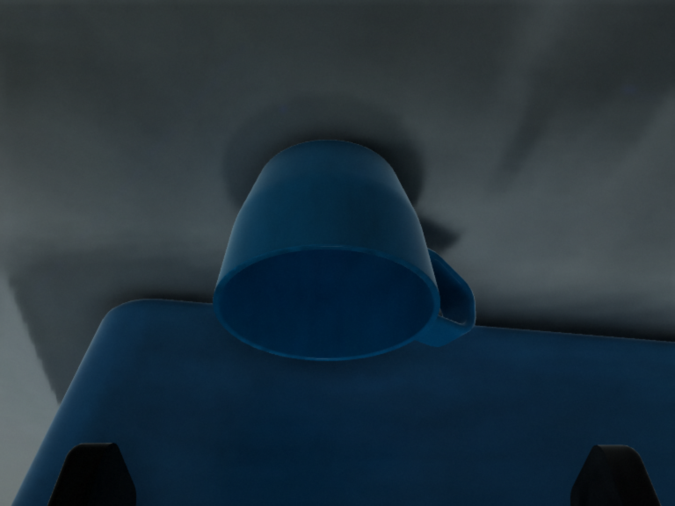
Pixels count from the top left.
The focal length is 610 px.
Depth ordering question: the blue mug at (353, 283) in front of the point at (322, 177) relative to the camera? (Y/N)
N.
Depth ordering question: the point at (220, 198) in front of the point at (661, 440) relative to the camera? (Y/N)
Y.
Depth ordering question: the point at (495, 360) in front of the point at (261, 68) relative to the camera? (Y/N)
N.
